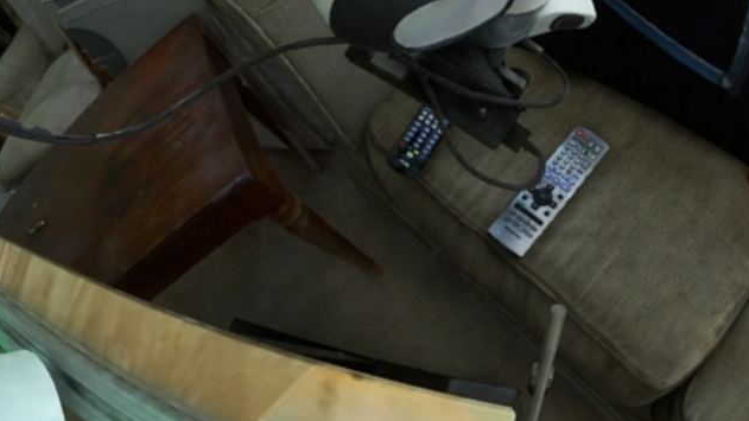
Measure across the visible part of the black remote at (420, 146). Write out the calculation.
True span ≈ 4.8 cm
Edge pixels: (401, 133), (432, 154)
Span in the image = √((432 - 401)² + (154 - 133)²) = 37 px
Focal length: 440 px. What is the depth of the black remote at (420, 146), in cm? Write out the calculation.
Depth = focal length · true span / span in the image = 440 · 4.8 / 37 = 57.1 cm
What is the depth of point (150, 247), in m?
0.469
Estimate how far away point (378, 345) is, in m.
0.961
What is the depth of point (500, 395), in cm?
76.6
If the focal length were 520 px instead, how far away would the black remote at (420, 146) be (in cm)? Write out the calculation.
Depth = focal length · true span / span in the image = 520 · 4.8 / 37 = 67.5 cm
